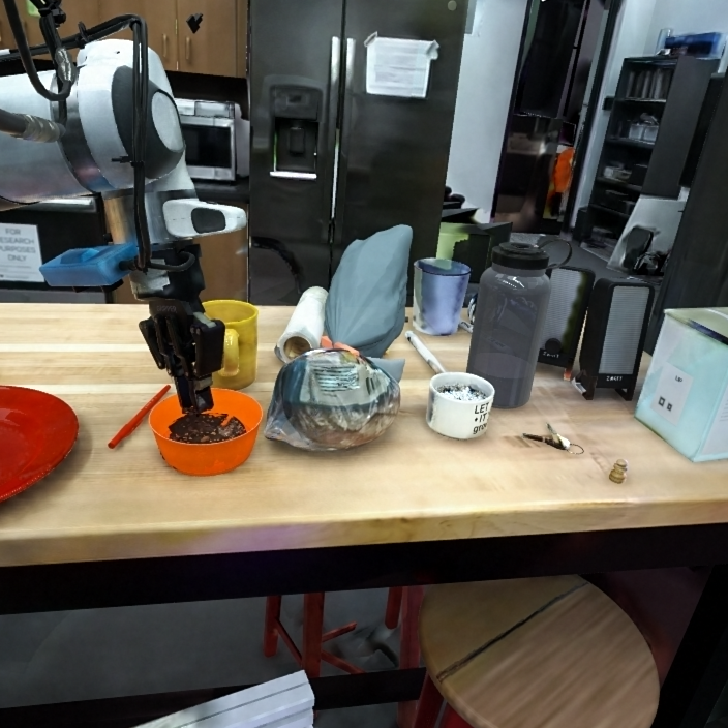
[request] Tell me the distance from the viewpoint to the orange container at <243, 403>. Answer in meters. Digits only.
[reply] 0.692
[request] Tell me if the tied bag at <349, 396> is nearer to the camera than 0.3 meters. True or false?
[reply] False.
[request] From the camera's point of view, which is nearer: the point at <142, 192> or the grey water bottle at <496, 357>?
[reply] point at <142, 192>
[request] Is the camera more than 0.58 meters away from the stool at <309, 651>? True or false?
[reply] True.
[request] How far off is the speaker at <629, 316> from whoever took this picture? Answer in meters. Digits only.
[reply] 0.810
